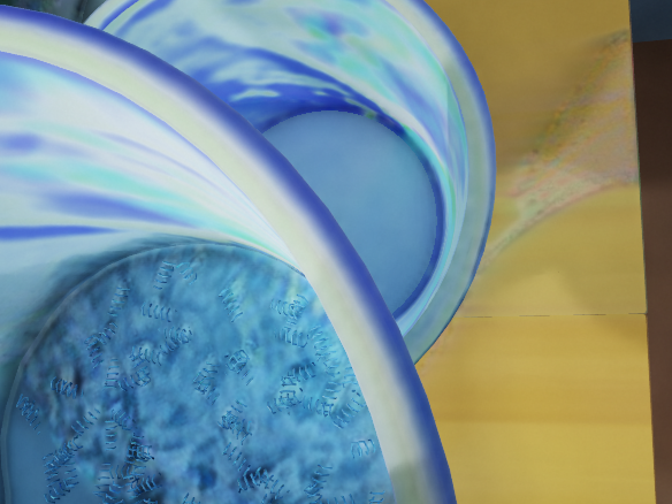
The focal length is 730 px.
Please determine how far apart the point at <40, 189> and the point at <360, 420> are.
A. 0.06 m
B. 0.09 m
B
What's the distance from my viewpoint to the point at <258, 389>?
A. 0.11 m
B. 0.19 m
B
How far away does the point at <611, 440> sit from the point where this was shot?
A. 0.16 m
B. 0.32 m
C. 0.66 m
B
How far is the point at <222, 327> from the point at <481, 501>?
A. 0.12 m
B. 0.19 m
B
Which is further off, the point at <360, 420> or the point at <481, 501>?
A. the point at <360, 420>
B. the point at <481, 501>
B
